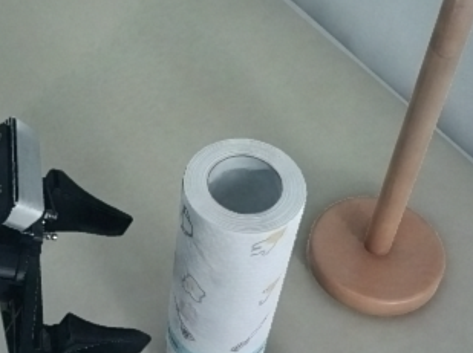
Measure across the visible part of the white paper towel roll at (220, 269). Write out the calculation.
Physical size ≈ 7.7 cm
Endpoints: (174, 258), (281, 285)
Size in pixels = √((281 − 174)² + (285 − 258)²) = 110 px
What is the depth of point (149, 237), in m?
0.826
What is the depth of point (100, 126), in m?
0.925
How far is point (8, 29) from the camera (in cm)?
102.7
